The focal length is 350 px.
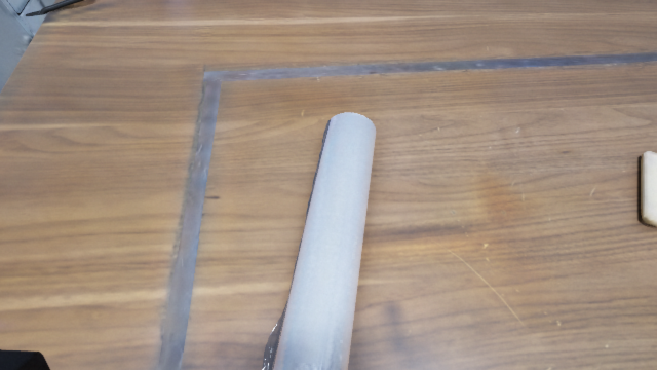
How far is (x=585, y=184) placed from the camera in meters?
0.331

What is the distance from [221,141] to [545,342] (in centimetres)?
32.0

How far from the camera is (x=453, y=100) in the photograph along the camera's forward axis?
1.262ft

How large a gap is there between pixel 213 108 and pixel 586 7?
53.1 centimetres

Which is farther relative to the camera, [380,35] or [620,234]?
[380,35]

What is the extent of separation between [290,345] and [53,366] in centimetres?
16.6

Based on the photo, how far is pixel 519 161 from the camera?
342 millimetres

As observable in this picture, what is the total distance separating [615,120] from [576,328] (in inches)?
9.66

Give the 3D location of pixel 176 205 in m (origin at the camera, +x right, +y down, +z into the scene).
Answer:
(-0.133, 0.017, 0.304)

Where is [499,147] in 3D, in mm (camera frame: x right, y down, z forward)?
(172, -38, 351)

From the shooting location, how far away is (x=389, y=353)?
24.7cm

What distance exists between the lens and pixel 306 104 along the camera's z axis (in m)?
0.374

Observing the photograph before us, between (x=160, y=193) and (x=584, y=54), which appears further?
(x=584, y=54)

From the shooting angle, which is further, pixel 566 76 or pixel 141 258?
pixel 566 76

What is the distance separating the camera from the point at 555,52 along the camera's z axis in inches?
17.16

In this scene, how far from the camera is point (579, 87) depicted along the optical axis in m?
0.403

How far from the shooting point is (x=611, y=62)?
43.0 cm
